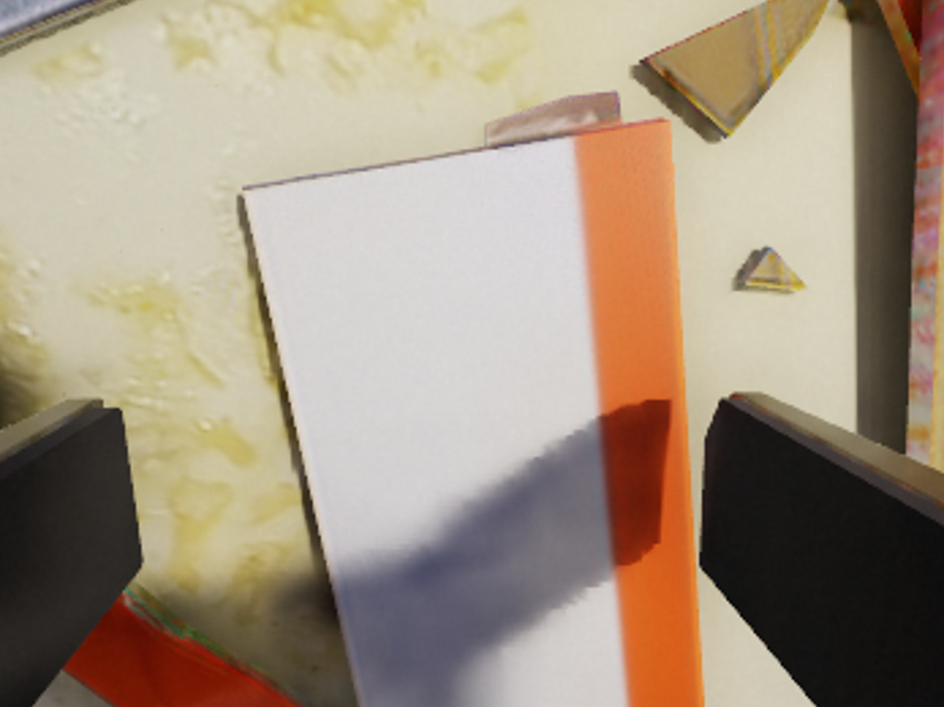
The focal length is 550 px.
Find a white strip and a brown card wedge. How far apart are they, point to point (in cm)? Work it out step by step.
White strip: at (550, 398), depth ≈ 8.2 cm
Brown card wedge: at (752, 55), depth ≈ 7.3 cm
Gap across the image ≈ 5.3 cm
Depth gap = 8.2 − 7.3 = 0.9 cm
Distance = √(gap across the image² + depth gap²) = √(5.3² + 0.9²) = 5.4 cm
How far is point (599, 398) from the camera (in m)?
0.082
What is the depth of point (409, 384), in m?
0.081
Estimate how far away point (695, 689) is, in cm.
9.3
